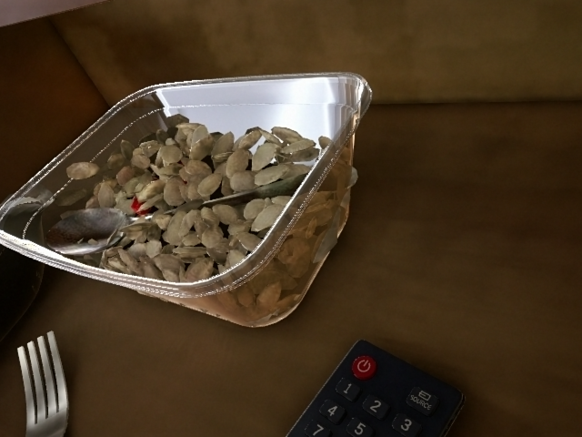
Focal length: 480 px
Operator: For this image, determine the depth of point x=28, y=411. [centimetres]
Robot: 24.0
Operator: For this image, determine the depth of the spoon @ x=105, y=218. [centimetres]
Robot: 27.6
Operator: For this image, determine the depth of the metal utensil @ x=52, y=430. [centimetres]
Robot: 22.8
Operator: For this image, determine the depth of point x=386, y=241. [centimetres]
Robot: 24.2
